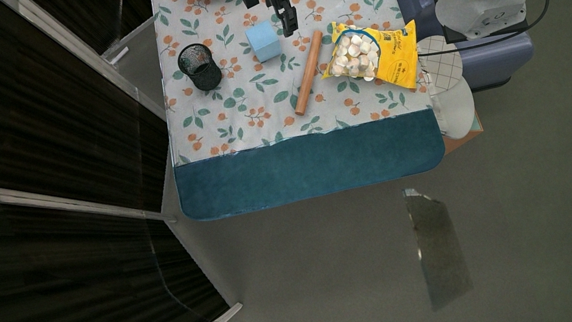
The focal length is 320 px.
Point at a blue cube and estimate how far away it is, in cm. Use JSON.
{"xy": [259, 37], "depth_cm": 84.1}
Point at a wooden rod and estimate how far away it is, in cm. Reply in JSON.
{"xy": [299, 112], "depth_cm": 83.0}
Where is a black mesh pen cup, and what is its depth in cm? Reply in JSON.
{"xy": [202, 79], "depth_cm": 84.0}
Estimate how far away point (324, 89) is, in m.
0.865
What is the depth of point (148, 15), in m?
1.691
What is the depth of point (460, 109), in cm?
109.2
